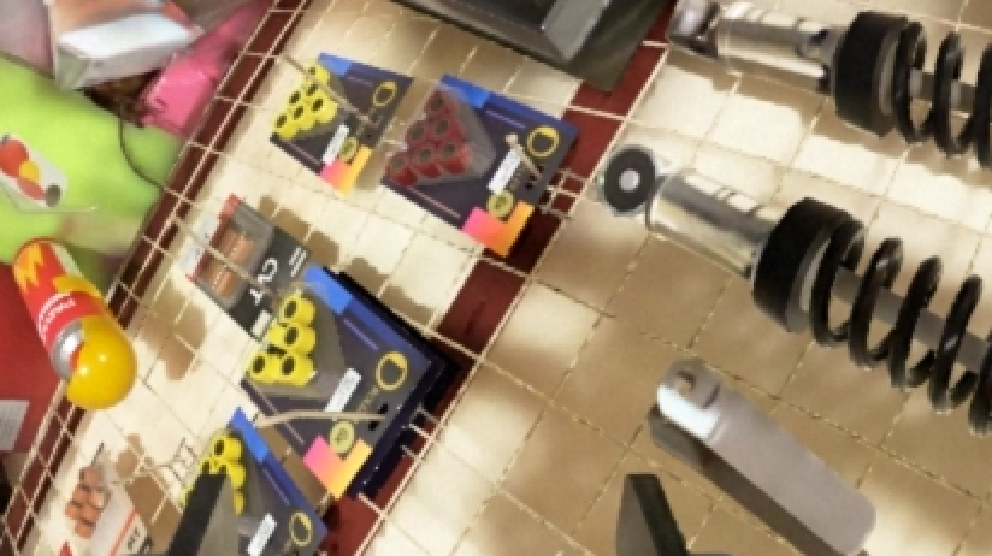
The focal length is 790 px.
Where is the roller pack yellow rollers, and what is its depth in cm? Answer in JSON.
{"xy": [331, 369], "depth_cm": 42.5}
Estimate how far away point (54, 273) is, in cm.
58.8
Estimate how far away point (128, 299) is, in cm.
69.6
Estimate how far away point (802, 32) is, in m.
0.30
